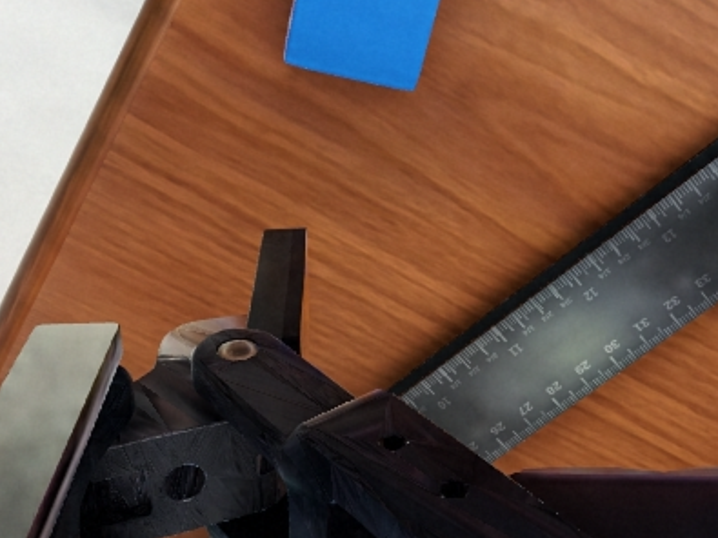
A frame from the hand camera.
Q1. Relative to the gripper, how far over to the left or right is the surface at (422, 22)? Say it as you would aloud.
A1. left by fifteen millimetres

Q2. Which do the jaws come closer to, the angle ruler @ (491, 415) or the surface at (473, 231)?
A2. the surface at (473, 231)

Q3. fingers to the surface at (655, 179) how far
Say it as you would aloud.
A3. ninety-nine millimetres

Q4. Question for the scene: gripper goes 30 millimetres ahead in its facing direction — is the surface at (422, 22) still beyond it? Write 1 for yes and 0 for no.
A4. 1

